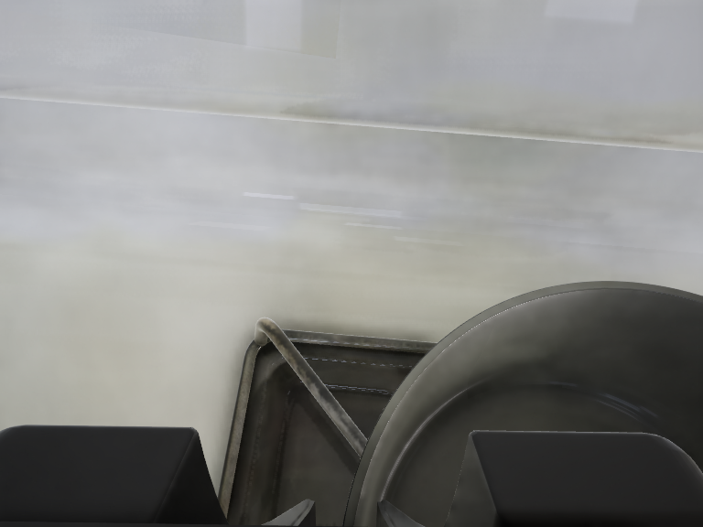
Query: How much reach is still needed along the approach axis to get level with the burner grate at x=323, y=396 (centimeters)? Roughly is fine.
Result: The burner grate at x=323, y=396 is 8 centimeters ahead.
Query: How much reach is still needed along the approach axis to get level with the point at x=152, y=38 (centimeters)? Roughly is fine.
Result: The point at x=152, y=38 is 7 centimeters ahead.
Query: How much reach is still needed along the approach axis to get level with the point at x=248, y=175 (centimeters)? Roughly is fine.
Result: The point at x=248, y=175 is 18 centimeters ahead.
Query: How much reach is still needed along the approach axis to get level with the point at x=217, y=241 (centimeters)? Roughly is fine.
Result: The point at x=217, y=241 is 18 centimeters ahead.
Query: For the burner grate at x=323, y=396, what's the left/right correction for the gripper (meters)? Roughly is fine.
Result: Around 0.01 meters to the left.
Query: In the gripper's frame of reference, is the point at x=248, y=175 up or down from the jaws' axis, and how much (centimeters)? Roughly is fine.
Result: It's 4 centimeters up in the gripper's frame.
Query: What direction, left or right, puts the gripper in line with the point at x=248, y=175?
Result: left
